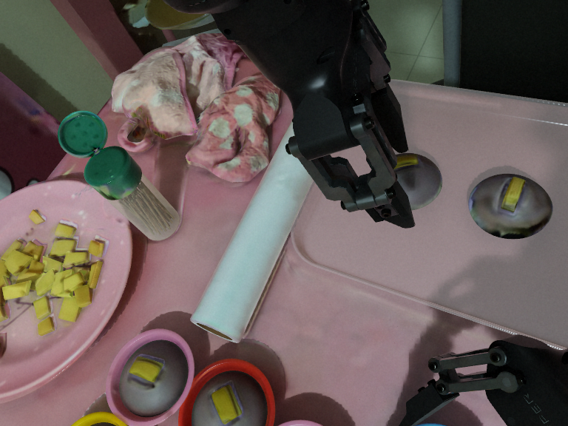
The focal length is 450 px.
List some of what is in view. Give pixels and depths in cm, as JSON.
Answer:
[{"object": "pink container", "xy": [114, 407], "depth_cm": 36.6}, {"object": "gray cake", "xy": [507, 212], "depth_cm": 35.9}, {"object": "light pink towel", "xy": [209, 72], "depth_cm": 56.6}, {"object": "white plastic wrap roll", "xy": [257, 247], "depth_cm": 39.1}, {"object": "pink polka dot towel", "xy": [225, 138], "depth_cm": 48.6}]

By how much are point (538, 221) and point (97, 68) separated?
4.148ft

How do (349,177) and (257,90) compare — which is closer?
(349,177)

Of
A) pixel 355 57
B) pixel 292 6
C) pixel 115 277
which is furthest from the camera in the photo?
pixel 115 277

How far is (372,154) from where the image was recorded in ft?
0.663

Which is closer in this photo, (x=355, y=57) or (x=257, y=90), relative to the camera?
(x=355, y=57)

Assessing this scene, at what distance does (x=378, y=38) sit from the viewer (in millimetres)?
249

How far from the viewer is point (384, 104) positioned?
0.276 metres

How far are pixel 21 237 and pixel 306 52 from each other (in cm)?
46.3

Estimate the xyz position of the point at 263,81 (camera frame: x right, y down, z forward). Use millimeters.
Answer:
(-23, -151, 519)

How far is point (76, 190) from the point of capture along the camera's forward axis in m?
0.509

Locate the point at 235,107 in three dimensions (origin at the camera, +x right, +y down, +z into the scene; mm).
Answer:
(-52, -114, 486)

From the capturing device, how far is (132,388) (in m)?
0.365

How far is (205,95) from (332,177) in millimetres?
362

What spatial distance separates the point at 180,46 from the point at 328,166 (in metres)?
0.448

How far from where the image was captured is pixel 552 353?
237 millimetres

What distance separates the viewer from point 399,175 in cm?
39.8

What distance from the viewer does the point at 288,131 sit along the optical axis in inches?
17.72
